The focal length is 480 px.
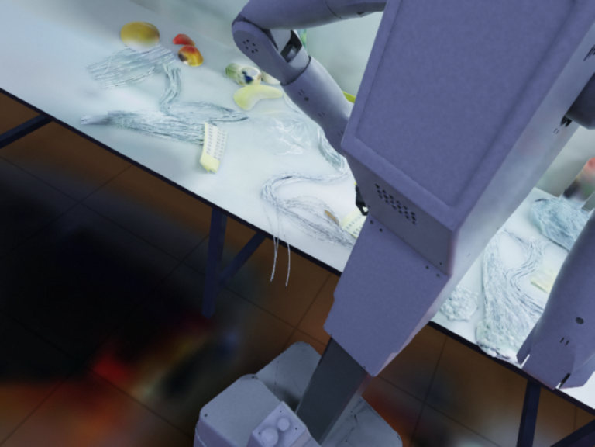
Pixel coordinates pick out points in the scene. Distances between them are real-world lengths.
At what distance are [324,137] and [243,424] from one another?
980 mm

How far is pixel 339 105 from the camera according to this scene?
1.126m

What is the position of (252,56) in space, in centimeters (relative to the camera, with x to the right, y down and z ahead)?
(-10.0, -37.0, 106.2)

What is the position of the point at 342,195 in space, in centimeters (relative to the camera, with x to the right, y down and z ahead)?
(14.9, -9.3, 157.2)

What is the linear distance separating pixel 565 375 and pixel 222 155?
1172 mm

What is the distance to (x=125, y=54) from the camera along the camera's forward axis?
1892 millimetres

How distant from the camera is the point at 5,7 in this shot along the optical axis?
1.958 m

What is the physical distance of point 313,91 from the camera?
1.084 meters

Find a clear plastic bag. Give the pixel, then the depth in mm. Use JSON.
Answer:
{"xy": [284, 130], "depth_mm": 1694}

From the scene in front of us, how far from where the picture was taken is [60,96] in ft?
5.358

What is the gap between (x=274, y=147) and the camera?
165.7 centimetres

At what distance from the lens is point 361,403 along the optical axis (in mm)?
1622

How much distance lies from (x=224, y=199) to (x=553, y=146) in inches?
38.07

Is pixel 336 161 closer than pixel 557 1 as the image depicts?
No

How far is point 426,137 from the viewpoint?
1.710 ft

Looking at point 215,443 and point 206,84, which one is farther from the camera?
point 206,84

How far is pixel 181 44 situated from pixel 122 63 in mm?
305

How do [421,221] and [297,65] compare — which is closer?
[421,221]
